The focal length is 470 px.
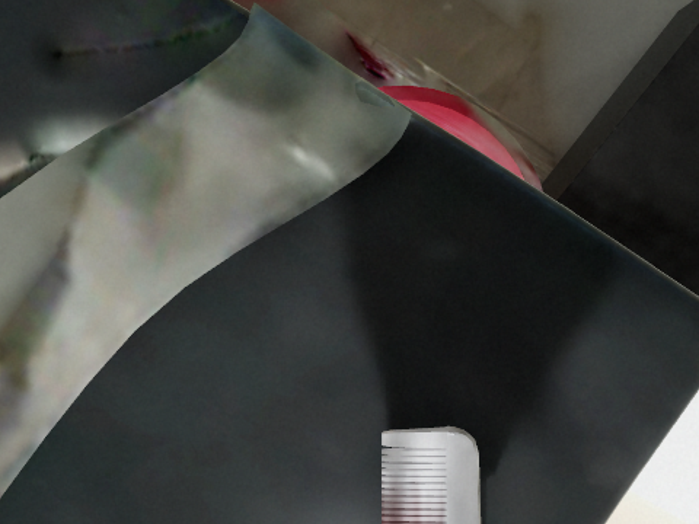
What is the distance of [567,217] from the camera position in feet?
0.41

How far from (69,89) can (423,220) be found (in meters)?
0.10

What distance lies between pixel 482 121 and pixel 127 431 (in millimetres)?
405

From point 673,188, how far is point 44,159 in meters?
0.90

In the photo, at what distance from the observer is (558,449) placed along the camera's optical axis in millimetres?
130

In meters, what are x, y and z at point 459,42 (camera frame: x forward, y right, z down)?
(1.003, 0.243, -0.467)

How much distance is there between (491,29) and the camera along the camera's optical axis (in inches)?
38.90

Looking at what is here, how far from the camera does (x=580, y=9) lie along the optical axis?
952 millimetres

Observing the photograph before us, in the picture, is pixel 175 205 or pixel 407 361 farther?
pixel 407 361

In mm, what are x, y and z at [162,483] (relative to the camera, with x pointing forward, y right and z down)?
(146, -54, 67)

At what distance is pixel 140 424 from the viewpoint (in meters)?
0.14

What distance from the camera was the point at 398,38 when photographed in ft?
3.36

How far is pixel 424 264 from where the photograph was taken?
0.13 m

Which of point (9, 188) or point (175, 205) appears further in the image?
point (9, 188)

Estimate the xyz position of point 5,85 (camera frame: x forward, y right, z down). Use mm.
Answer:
(139, -88, -46)

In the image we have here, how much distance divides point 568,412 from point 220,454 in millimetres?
103

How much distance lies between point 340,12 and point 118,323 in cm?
108.5

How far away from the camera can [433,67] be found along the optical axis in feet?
3.35

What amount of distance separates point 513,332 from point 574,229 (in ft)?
0.11

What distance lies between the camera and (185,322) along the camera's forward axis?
139mm
